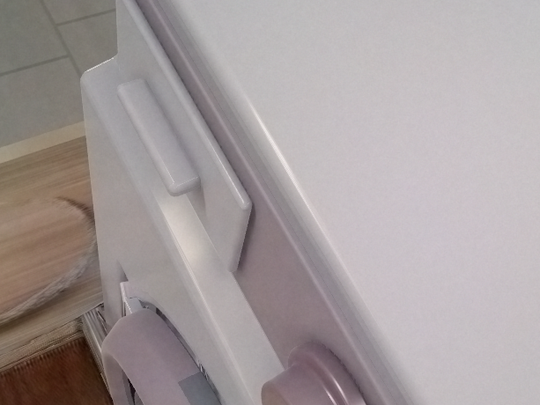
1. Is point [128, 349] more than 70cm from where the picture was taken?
No.
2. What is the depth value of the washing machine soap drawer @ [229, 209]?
Roughly 25.4cm.
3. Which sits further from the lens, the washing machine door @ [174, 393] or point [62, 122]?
Point [62, 122].
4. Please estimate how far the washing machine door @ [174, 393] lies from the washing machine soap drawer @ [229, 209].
Roughly 11.6cm.
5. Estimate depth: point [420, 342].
Roughly 19.6cm.
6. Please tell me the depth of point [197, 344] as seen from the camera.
Roughly 32.3cm.
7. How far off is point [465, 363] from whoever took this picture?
Roughly 19.5cm.
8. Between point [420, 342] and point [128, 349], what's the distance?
Roughly 20.8cm.
